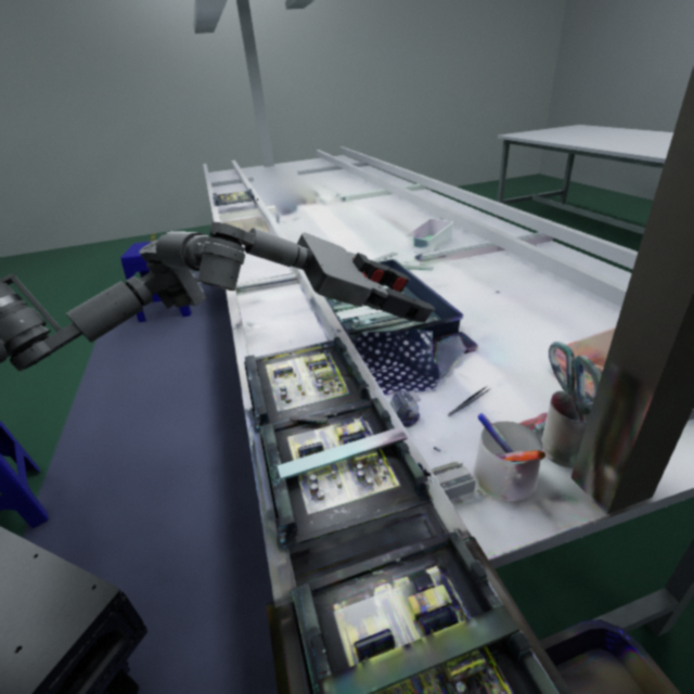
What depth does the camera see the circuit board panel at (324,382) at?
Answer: 2.6 feet
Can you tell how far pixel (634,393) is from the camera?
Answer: 1.7 feet
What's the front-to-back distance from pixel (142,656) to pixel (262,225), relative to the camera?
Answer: 2.5 feet
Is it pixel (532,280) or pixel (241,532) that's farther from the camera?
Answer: pixel (241,532)
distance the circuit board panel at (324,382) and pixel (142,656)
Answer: 3.3 feet
